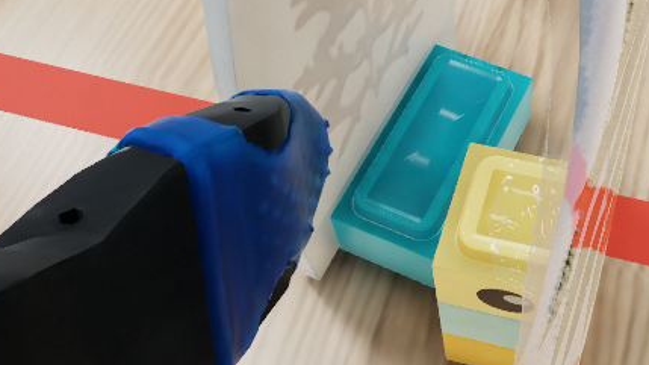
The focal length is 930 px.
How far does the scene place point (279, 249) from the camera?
10.8 centimetres

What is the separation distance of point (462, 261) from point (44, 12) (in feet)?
0.64

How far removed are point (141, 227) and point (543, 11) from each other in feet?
0.77

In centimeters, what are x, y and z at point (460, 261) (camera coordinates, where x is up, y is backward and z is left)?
(-1.7, -19.5, -2.9)

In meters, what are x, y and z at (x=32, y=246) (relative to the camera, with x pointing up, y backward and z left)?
(-0.005, -0.079, 0.023)

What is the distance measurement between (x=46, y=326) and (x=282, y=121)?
0.04m

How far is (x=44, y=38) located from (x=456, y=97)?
14.5 cm

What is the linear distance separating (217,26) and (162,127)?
7.7cm

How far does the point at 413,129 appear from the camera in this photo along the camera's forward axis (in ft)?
0.84

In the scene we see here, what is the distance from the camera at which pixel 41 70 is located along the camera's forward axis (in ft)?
1.04

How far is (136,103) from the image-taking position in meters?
0.30

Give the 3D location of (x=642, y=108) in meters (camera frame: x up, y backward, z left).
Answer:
(0.022, -0.272, -0.097)

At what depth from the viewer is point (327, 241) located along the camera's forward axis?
10.05 inches

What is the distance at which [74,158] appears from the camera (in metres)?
0.30

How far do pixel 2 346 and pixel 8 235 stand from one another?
0.050 ft

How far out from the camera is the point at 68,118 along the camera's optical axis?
0.999 ft

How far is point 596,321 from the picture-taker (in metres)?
0.24

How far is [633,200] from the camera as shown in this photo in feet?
0.84
